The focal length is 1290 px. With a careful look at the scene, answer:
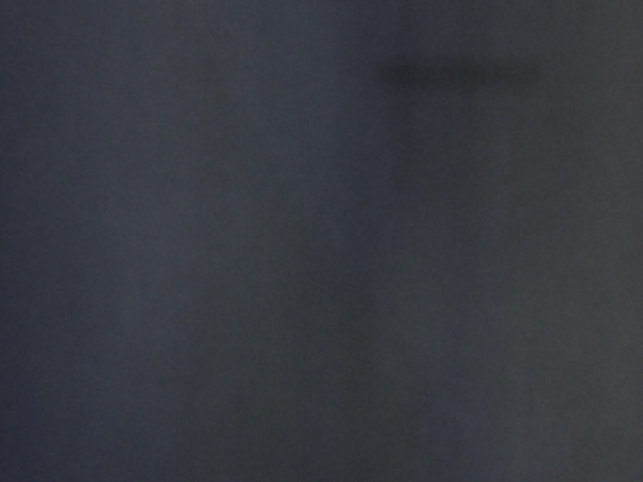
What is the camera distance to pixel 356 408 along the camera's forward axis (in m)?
0.067

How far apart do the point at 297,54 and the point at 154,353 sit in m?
0.017

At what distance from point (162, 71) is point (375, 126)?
11 mm

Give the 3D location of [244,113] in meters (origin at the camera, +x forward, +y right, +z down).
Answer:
(0.065, -0.004, -0.006)

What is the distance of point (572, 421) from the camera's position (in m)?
0.067

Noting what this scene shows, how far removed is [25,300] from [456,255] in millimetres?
23

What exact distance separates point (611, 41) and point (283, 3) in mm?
16

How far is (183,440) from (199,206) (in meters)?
0.013

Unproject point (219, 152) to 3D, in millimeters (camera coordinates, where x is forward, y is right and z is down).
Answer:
(66, -5, -4)

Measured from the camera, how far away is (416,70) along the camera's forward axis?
64 mm

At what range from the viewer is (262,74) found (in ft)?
0.212

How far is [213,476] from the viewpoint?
0.068 m

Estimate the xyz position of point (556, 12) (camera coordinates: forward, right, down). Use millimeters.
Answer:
(63, 12, -11)

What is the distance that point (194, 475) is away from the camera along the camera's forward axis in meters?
0.069

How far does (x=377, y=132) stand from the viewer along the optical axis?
0.065 m

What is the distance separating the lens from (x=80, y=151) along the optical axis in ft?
0.219

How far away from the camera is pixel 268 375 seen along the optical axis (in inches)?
2.64
